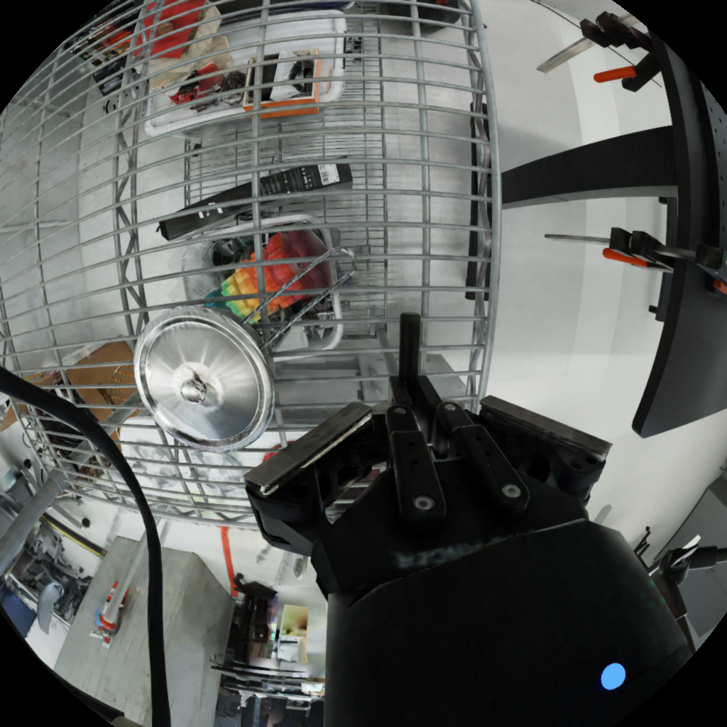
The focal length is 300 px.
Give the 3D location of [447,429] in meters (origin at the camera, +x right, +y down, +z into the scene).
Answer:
(0.032, 0.026, 0.112)

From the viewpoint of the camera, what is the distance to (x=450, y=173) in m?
0.765

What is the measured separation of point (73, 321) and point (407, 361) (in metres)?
0.267

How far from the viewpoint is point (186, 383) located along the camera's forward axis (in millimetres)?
154

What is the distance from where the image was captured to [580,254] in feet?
2.844

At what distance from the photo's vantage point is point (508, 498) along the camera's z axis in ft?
0.227

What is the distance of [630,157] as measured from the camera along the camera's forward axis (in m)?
0.217

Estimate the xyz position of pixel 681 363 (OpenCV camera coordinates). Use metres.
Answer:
(0.309, 0.000, 0.178)

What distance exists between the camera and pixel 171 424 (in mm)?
174

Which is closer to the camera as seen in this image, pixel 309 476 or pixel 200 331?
pixel 309 476

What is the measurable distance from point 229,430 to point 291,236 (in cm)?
41.2

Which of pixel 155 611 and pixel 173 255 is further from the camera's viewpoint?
pixel 173 255

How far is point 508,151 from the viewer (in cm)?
73.1

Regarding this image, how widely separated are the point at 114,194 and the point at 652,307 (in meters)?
1.699

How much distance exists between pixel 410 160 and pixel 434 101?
2.873ft

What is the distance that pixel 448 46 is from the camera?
1.877 ft

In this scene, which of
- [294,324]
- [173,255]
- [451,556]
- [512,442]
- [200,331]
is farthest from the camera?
[173,255]

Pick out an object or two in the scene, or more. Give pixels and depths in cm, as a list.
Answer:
- black rod (408, 361): 15.6 cm
- steel saucepan (306, 270): 14.5 cm
- silver pot lid (185, 365): 15.8 cm
